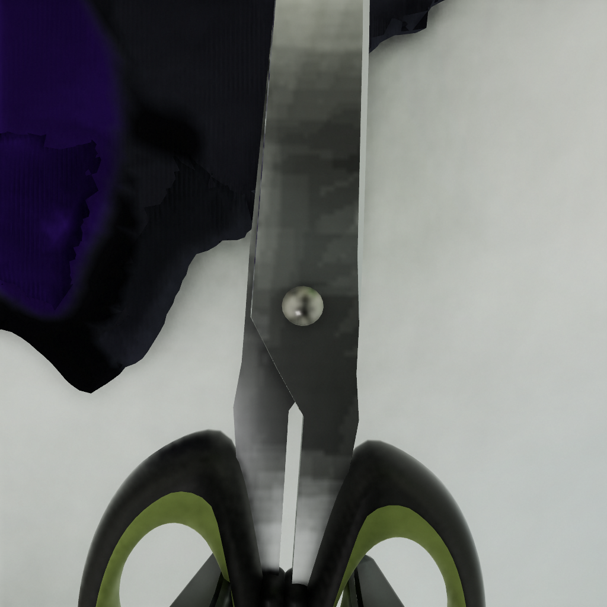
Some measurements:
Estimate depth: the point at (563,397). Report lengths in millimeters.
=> The point at (563,397) sits about 145 mm away.
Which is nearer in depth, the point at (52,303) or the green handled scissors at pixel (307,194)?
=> The nearer one is the green handled scissors at pixel (307,194).
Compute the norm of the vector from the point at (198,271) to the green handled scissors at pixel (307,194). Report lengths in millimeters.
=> Just about 72 mm.
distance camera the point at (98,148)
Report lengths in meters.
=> It's 0.096 m away.
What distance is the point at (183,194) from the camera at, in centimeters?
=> Approximately 9.4 cm.
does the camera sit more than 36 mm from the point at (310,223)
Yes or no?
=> Yes
